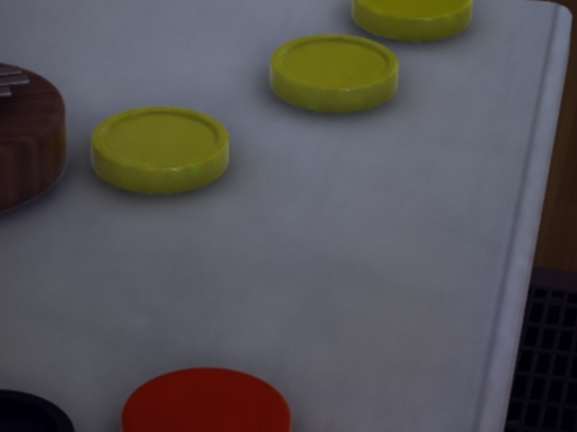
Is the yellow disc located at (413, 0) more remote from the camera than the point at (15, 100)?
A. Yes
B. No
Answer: A
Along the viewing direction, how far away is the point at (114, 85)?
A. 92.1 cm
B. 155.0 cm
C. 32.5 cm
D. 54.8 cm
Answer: D
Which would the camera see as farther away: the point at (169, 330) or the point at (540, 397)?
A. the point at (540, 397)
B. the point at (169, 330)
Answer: A
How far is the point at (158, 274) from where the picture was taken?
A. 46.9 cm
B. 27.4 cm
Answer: A
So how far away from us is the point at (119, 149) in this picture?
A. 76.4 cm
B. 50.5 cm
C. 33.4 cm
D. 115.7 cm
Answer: B
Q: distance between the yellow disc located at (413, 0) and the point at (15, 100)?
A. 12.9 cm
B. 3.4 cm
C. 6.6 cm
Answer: A
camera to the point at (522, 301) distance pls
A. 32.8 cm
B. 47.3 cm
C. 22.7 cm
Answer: B
